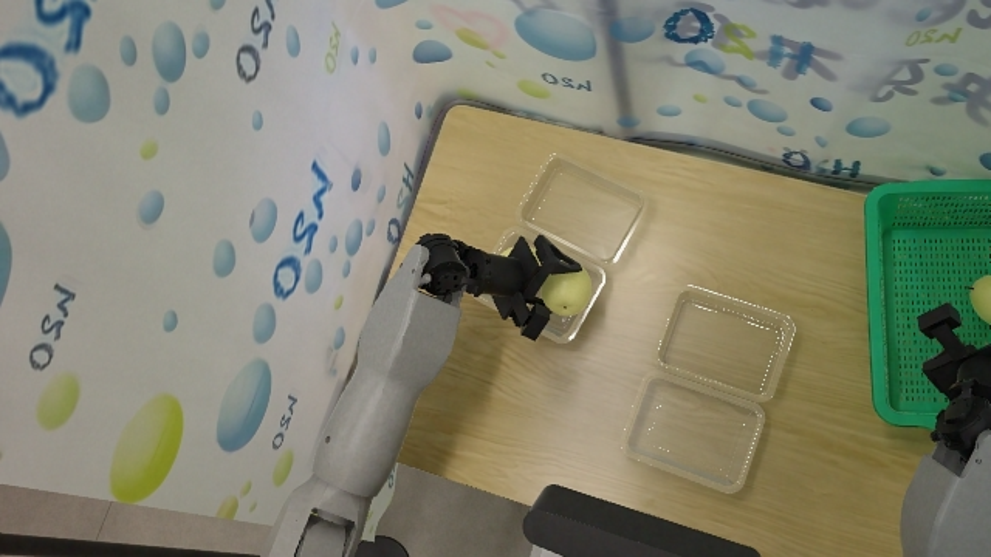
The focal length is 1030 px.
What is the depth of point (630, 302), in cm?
159.4
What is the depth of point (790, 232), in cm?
157.8
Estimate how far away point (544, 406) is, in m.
1.574
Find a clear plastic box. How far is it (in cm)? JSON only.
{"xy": [700, 339], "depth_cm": 155.4}
